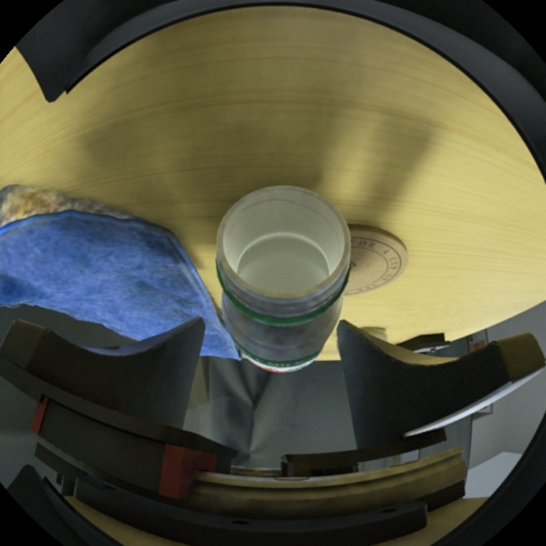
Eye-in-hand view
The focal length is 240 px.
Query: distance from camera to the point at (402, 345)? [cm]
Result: Approx. 47 centimetres.
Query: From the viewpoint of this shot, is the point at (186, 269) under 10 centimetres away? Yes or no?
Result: No.
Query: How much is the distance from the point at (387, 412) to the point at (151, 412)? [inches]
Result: Approx. 4 inches.
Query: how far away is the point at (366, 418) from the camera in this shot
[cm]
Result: Approx. 9 centimetres.
